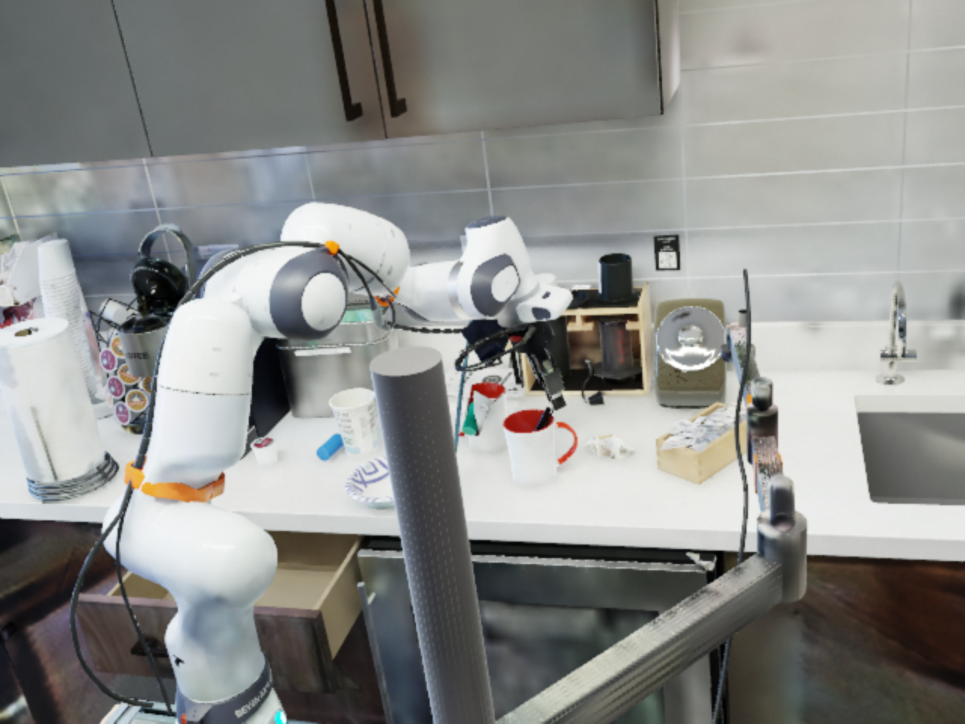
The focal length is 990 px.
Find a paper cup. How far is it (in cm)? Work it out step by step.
Position in the image: (347, 411)
Endpoints: (351, 389), (355, 456)
Apparent size = sqrt((355 - 351)^2 + (456 - 389)^2) = 67 px
Physical size ≈ 13.3 cm
Distance from the camera = focal length * physical size / apparent size = 990 * 13.3 / 67 = 196.5 cm
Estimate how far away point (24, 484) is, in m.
1.997
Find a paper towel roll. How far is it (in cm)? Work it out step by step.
Position in the image: (53, 391)
Endpoints: (25, 321), (69, 479)
Apparent size = sqrt((69 - 25)^2 + (479 - 321)^2) = 164 px
Physical size ≈ 31.2 cm
Distance from the camera = focal length * physical size / apparent size = 990 * 31.2 / 164 = 188.3 cm
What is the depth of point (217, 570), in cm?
111.0
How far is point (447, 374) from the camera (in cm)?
221.6
